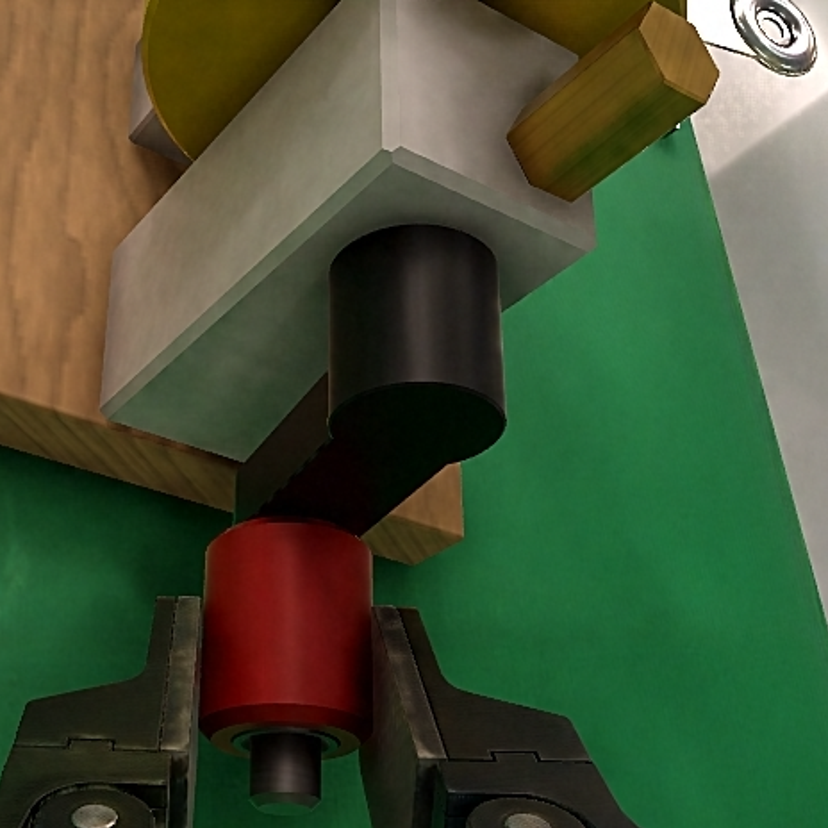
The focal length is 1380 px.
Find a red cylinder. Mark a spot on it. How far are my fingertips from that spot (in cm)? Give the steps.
Where the fingertips would meet: at (281, 673), depth: about 16.6 cm
Red cylinder: at (275, 643), depth: about 15.1 cm
Forward = object depth - fingertip depth = 15.1 - 16.6 = -1.5 cm
Right of the fingertips: about -0.1 cm
Down from the fingertips: about -0.5 cm
Straight-line distance = sqrt(forward^2 + right^2 + down^2) = sqrt((-1.5)^2 + (-0.1)^2 + (-0.5)^2) = 1.6 cm
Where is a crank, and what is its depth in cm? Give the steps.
Location: (404, 314)
Edge pixels: (327, 369), (492, 444)
Size in pixels = sqrt((492 - 327)^2 + (444 - 369)^2) = 181 px
Actual size: about 1.9 cm
Distance = focal length * actual size / size in pixels = 1380 * 1.9 / 181 = 14.5 cm
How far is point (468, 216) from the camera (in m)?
0.139
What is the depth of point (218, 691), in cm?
15.2
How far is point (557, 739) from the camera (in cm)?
13.1
